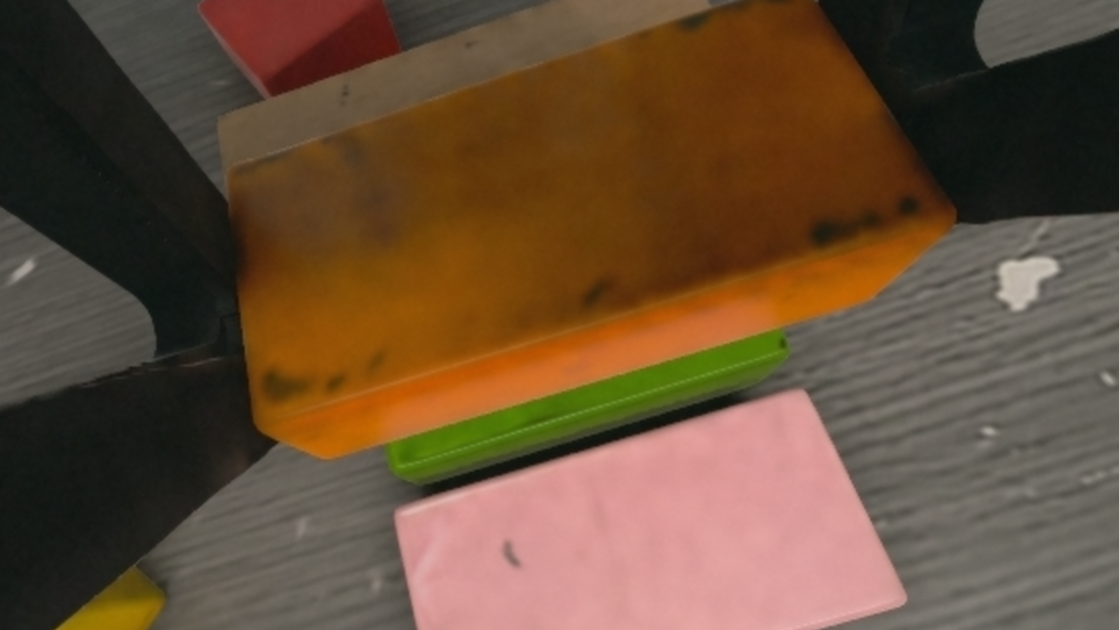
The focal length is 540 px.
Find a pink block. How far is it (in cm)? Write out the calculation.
Position in the image: (803, 548)
Endpoints: (413, 617), (857, 494)
Size in pixels = √((857 - 413)² + (617 - 494)²) = 461 px
Physical size ≈ 5.9 cm
Distance from the camera = focal length · physical size / size in pixels = 540 · 5.9 / 461 = 6.9 cm
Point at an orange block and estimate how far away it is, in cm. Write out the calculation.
Position in the image: (400, 283)
Endpoints: (243, 332), (894, 119)
Size in pixels = √((894 - 243)² + (332 - 119)²) = 685 px
Physical size ≈ 5.6 cm
Distance from the camera = focal length · physical size / size in pixels = 540 · 5.6 / 685 = 4.4 cm
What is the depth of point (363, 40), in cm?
11.2
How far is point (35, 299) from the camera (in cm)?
11.8
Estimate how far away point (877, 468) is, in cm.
8.4
